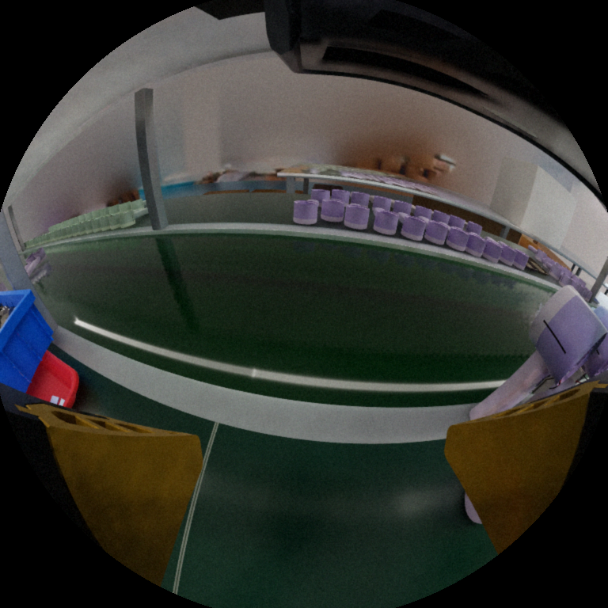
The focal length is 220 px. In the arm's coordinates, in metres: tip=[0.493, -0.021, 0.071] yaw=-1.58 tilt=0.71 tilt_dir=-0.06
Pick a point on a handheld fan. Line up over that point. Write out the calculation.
Handheld fan: pixel (544, 365)
Going straight down, the gripper lands at: (309, 477)
Error right in the image ≈ 0.184 m
Error up in the image ≈ 0.026 m
Image right, in the arm's axes = (cos(yaw), sin(yaw)) = (cos(-1.58), sin(-1.58)) = (-0.009, -1.000)
Image up, in the arm's axes = (-sin(yaw), cos(yaw)) = (1.000, -0.009)
Move = error right × image right + error up × image up = 0.184 × (-0.009, -1.000) + 0.026 × (1.000, -0.009) = (0.024, -0.184) m
Target = tip + move = (0.493, -0.021) + (0.024, -0.184) = (0.517, -0.205) m
Length of the move = √(0.024² + (-0.184)²) = 0.186 m
Already lined up (within 0.02 m)? 0.186 ≥ 0.02, so no
